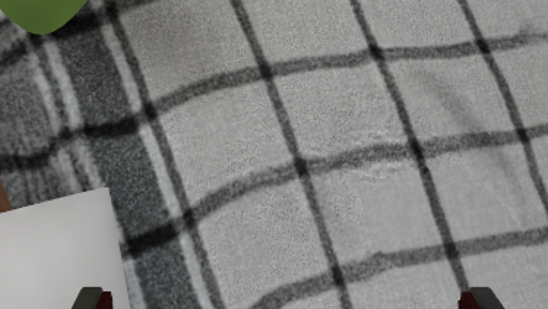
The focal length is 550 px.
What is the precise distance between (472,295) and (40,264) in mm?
137

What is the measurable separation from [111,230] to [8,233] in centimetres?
4.2

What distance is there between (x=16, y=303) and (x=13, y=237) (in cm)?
2.2

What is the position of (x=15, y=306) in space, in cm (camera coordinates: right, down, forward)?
(-8.7, 5.1, 18.2)

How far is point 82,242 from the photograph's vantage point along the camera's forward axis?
19.6 cm

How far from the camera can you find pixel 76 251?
0.194m

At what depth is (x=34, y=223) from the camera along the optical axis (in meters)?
0.185

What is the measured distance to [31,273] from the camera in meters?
0.184

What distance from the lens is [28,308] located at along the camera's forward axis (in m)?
0.183

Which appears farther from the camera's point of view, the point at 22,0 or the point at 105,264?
the point at 105,264

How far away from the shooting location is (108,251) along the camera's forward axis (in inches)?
8.21

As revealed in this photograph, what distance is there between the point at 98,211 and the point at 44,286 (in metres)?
0.033

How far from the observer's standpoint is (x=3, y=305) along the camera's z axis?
181mm

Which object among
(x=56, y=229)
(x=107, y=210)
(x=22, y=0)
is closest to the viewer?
(x=22, y=0)

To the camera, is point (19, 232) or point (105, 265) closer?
point (19, 232)

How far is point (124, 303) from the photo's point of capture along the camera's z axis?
21.4 centimetres

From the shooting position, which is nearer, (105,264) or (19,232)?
(19,232)

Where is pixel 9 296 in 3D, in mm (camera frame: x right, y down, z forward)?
(-89, 48, 182)

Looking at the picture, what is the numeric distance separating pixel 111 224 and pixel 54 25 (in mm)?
80

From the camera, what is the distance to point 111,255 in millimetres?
210

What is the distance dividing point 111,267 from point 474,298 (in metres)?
0.132

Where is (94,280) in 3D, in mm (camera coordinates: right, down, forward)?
(-66, 46, 198)

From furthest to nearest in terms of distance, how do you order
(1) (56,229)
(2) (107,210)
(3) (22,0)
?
(2) (107,210) > (1) (56,229) > (3) (22,0)
